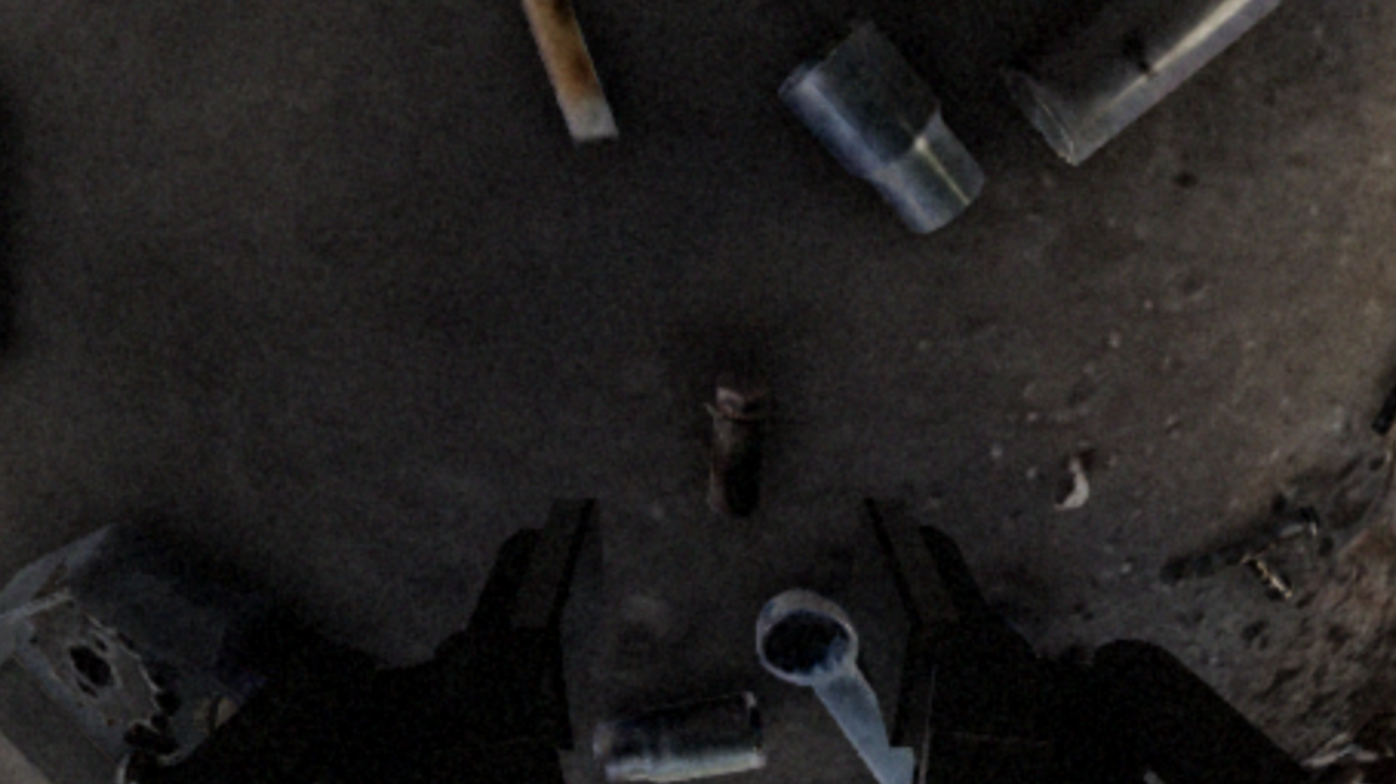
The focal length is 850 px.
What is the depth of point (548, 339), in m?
0.173
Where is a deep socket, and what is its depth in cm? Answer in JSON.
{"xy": [1111, 63], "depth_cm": 12.5}
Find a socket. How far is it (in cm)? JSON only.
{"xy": [631, 748], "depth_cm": 20.4}
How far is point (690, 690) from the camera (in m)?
0.216
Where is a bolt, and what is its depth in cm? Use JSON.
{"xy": [730, 490], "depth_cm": 17.5}
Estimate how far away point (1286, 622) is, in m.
0.210
